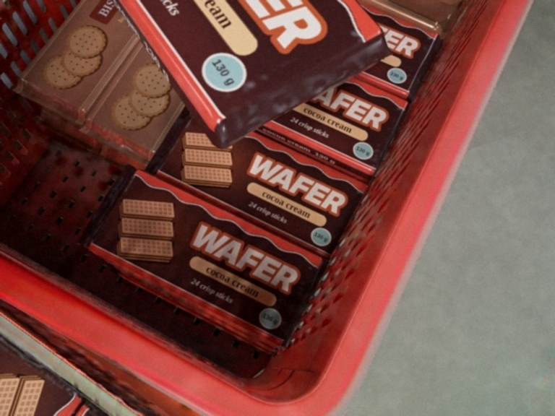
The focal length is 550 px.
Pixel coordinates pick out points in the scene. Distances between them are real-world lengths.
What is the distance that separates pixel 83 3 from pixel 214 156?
0.238 metres

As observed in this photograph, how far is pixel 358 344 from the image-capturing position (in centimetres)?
24.2

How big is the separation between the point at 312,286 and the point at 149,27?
0.293 m

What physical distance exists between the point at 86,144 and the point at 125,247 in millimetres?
196

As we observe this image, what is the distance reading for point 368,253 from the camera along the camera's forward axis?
284 millimetres

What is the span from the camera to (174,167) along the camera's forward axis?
0.526m

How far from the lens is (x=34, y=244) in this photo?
2.059 ft

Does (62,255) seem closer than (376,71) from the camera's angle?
No

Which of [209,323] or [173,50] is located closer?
[173,50]

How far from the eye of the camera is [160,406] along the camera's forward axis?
21.66 inches

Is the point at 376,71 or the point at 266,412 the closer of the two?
the point at 266,412

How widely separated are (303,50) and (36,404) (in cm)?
32.3

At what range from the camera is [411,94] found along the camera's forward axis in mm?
530

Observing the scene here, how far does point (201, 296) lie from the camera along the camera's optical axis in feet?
1.515

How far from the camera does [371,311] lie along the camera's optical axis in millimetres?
247

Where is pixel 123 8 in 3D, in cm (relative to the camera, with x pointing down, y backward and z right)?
(-8.6, -23.7, -6.6)

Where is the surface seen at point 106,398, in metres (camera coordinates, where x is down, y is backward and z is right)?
(0.118, -0.339, -0.106)

